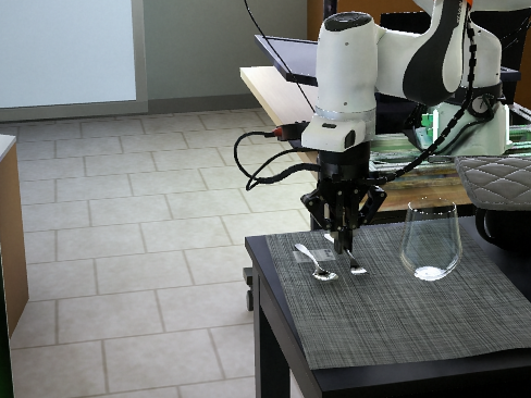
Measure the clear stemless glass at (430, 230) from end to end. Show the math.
True span ≈ 12.2 cm
Edges: (430, 197), (430, 280)
Apparent span = 280 - 197 = 83 px
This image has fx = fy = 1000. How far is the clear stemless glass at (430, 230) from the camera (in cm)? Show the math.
Distance = focal length * true span / apparent span = 1000 * 12.2 / 83 = 147.0 cm
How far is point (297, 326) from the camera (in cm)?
131.1
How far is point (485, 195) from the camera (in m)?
1.47
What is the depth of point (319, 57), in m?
1.42
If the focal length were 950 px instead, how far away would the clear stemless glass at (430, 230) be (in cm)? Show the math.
Distance = focal length * true span / apparent span = 950 * 12.2 / 83 = 139.6 cm
